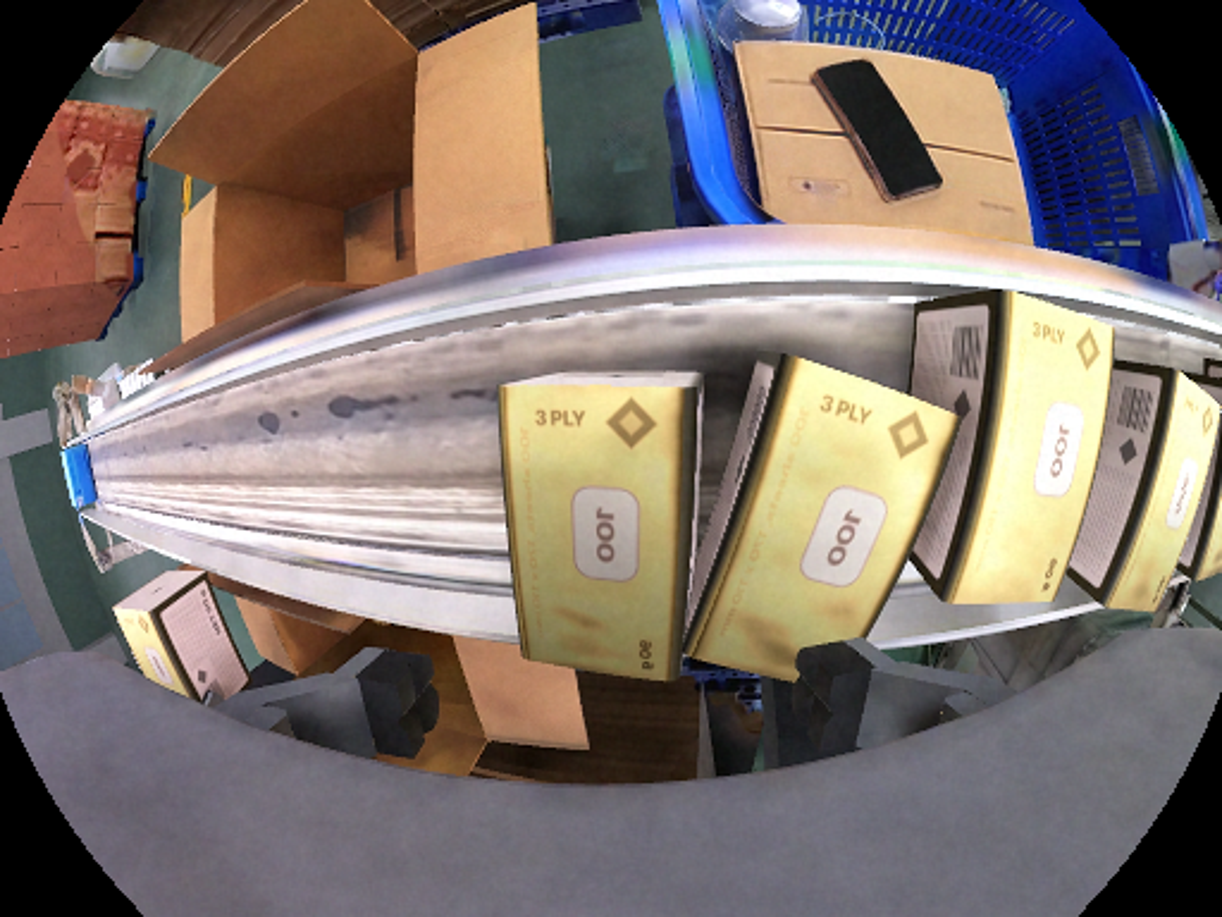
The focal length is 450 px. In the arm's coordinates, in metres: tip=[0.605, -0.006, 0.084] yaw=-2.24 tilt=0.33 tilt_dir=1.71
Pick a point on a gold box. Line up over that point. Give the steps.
Gold box: at (564, 433)
Where the gripper would land: (659, 548)
Offset right in the picture ~ -0.032 m
Offset up in the picture ~ 0.039 m
Picture right, in the arm's axes = (cos(yaw), sin(yaw)) = (cos(-2.24), sin(-2.24)) = (-0.620, -0.784)
Picture up, in the arm's axes = (-sin(yaw), cos(yaw)) = (0.784, -0.620)
Move = offset right * picture right + offset up * picture up = -0.032 * (-0.620, -0.784) + 0.039 * (0.784, -0.620) = (0.050, 0.001) m
Target = tip + move = (0.605, -0.006) + (0.050, 0.001) = (0.655, -0.005) m
Distance to move = sqrt(0.050**2 + 0.001**2) = 0.050 m
Lined up before the move (within 0.02 m)? 0.050 >= 0.02, so no
